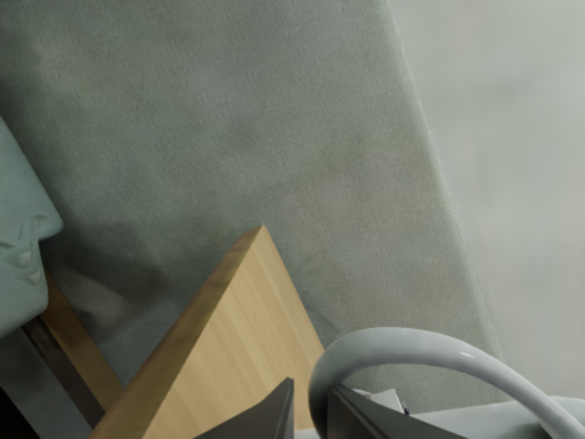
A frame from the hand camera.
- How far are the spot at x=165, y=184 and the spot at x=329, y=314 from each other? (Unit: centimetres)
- Approximately 39.8 centimetres
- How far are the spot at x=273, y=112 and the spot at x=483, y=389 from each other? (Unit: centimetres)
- Approximately 70.9 centimetres
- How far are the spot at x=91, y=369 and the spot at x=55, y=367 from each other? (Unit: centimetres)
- Approximately 11.0 centimetres
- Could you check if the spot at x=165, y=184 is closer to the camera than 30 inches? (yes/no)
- Yes
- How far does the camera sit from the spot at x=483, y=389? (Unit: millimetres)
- Approximately 621 millimetres
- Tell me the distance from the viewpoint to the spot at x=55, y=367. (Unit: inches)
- Approximately 25.2 inches
